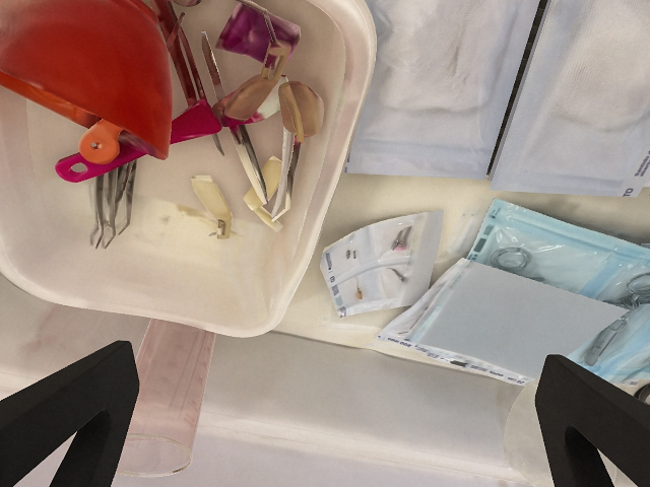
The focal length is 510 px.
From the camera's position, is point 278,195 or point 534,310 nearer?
point 278,195

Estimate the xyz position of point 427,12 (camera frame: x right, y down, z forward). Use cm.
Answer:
(5.4, -12.2, 26.9)

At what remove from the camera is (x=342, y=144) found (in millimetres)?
285

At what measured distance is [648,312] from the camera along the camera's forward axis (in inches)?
18.48

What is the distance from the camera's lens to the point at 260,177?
0.361 meters

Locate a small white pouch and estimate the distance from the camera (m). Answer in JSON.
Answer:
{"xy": [402, 264], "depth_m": 0.448}

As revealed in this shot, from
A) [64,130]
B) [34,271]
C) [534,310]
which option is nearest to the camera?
[64,130]

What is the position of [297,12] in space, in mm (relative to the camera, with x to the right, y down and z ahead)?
(-16, -130, 287)

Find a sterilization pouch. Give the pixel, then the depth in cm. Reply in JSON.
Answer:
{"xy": [442, 327], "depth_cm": 49.7}

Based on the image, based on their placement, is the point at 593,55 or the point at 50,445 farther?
the point at 593,55

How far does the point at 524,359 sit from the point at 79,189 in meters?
0.437

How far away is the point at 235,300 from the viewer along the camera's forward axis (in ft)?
1.414

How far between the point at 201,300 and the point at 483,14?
297 millimetres

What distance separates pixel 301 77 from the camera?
317 mm

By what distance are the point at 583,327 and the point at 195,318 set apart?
341 mm

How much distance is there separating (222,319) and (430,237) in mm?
184

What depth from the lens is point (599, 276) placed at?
1.396ft

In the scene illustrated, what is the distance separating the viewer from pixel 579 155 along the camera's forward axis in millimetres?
326

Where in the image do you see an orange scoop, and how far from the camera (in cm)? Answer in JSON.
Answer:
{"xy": [104, 140], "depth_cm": 32.4}

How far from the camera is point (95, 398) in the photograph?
0.312 ft
